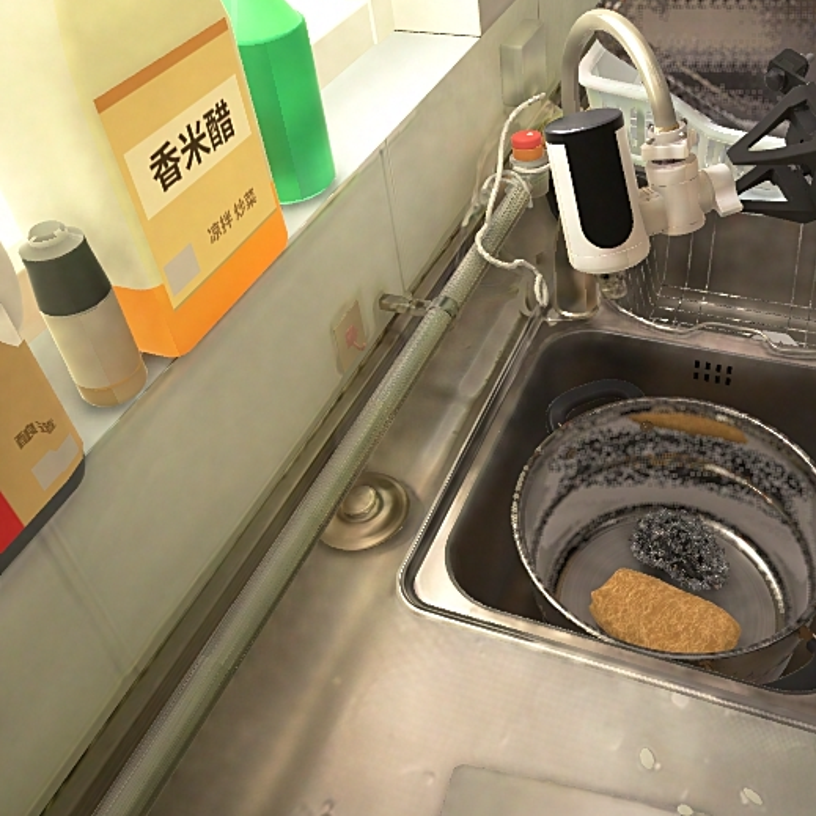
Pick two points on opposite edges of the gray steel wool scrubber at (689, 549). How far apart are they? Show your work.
Actual size ≈ 10.3 cm
Opposite edges: (638, 520), (727, 570)
Apparent size = √((727 − 638)² + (570 − 520)²) = 102 px
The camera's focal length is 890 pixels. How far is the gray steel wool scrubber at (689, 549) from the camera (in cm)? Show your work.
Distance from the camera = focal length × actual size / apparent size = 890 × 10.3 / 102 = 89.9 cm
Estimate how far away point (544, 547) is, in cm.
91.6
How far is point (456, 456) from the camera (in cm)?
82.0
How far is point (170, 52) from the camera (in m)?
0.532
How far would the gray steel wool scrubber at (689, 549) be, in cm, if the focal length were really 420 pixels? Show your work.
Distance from the camera = focal length × actual size / apparent size = 420 × 10.3 / 102 = 42.4 cm
